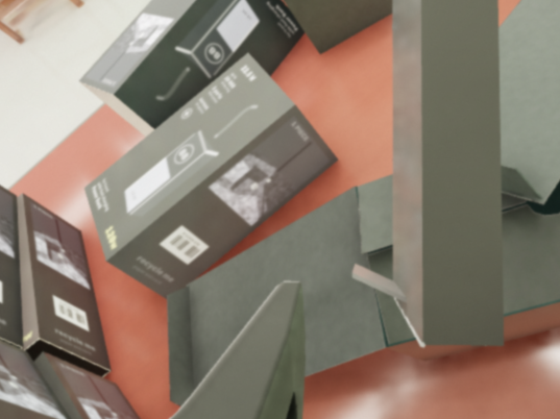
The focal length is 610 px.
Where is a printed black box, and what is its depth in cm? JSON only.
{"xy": [198, 163], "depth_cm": 45.7}
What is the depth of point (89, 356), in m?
0.462
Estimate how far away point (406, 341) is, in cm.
30.7
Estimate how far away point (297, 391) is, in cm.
8.0
